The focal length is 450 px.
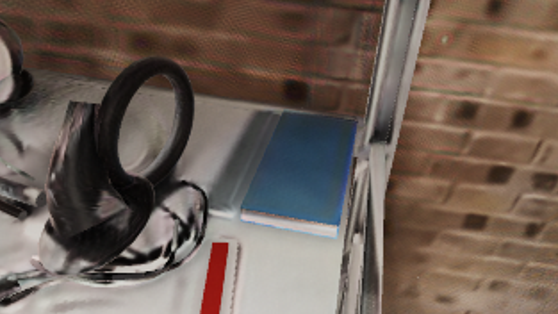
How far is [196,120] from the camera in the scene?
643 mm

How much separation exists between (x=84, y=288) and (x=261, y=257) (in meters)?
0.160

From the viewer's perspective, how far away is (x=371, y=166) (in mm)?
620

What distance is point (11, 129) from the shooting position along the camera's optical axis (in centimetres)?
60.9

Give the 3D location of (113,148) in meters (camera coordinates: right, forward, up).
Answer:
(-0.153, 0.432, 0.008)

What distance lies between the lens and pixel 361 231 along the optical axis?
2.647 ft

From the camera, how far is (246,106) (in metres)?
0.677

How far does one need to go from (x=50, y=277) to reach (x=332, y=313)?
10.14 inches

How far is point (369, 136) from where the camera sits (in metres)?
0.653

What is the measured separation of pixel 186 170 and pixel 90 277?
0.577ft

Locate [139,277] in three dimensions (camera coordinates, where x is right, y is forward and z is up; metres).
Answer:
(-0.122, 0.413, -0.107)

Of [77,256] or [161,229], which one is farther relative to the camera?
[161,229]

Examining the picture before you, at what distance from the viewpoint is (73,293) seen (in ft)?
1.363

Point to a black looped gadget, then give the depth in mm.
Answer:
(77, 211), 415 mm

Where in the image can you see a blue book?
(291, 175)

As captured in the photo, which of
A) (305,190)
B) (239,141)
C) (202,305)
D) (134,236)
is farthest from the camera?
(239,141)

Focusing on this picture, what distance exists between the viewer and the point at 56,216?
0.420 metres

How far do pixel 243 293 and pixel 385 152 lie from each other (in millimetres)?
339

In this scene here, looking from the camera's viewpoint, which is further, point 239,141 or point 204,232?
point 239,141
